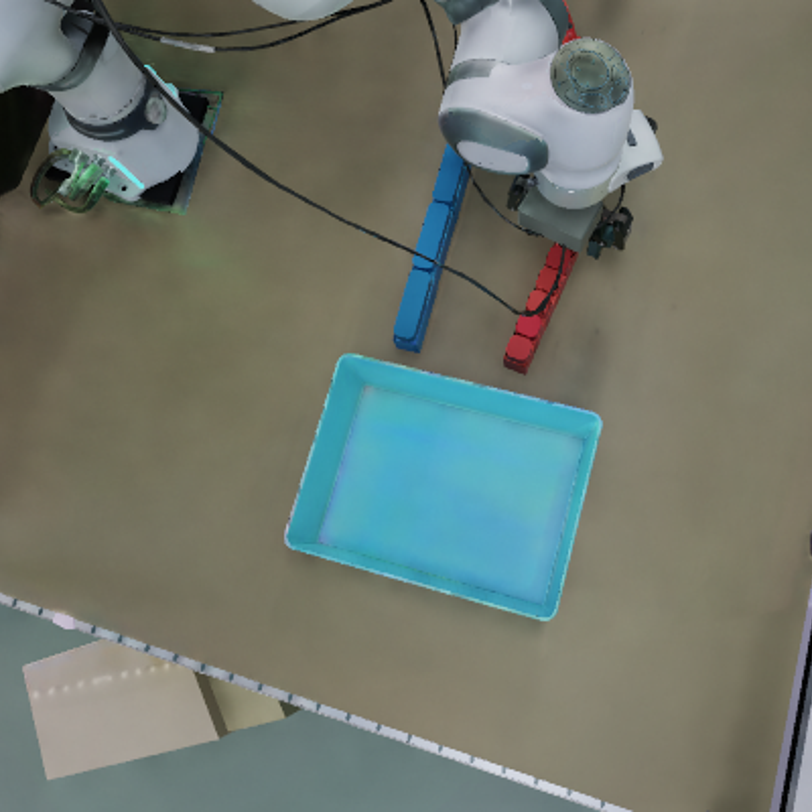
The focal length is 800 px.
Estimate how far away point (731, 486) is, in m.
0.99
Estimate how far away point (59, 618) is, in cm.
104.2
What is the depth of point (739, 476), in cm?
99.0
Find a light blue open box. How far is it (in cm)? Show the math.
Pixel: (423, 488)
Endpoints: (310, 452), (580, 519)
Span in pixels = sqrt((580 - 310)^2 + (519 - 452)^2) = 278 px
True span: about 33.3 cm
Distance = focal length * true span / span in pixels = 800 * 33.3 / 278 = 95.8 cm
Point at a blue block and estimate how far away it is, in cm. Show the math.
Pixel: (407, 340)
Endpoints: (404, 348), (425, 272)
Span in pixels = sqrt((425 - 404)^2 + (348 - 272)^2) = 79 px
True span: about 10.2 cm
Distance = focal length * true span / span in pixels = 800 * 10.2 / 79 = 103.3 cm
